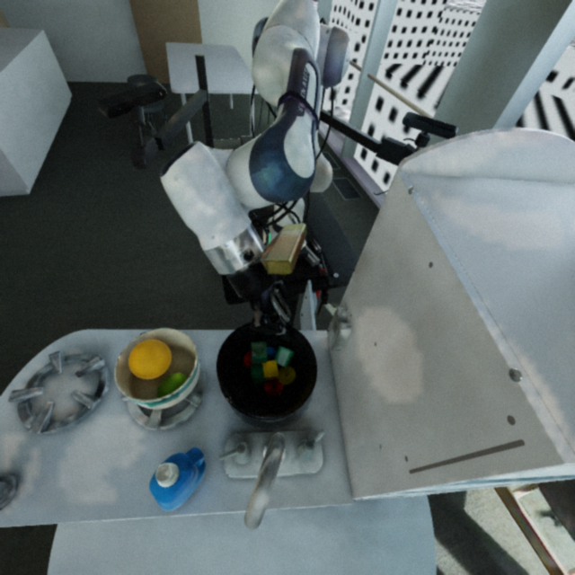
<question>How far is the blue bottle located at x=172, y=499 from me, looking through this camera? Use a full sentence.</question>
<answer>Along the camera's viewing axis, the blue bottle located at x=172, y=499 is 34.3cm out.</answer>
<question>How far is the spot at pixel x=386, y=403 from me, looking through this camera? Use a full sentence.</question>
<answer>Along the camera's viewing axis, the spot at pixel x=386, y=403 is 32.7cm out.</answer>
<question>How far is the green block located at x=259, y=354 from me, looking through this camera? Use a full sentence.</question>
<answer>Along the camera's viewing axis, the green block located at x=259, y=354 is 49.9cm out.</answer>
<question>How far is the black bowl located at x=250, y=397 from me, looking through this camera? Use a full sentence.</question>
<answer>Along the camera's viewing axis, the black bowl located at x=250, y=397 is 49.1cm out.</answer>
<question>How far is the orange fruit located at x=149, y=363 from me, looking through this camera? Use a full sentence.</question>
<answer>Along the camera's viewing axis, the orange fruit located at x=149, y=363 is 44.4cm out.</answer>
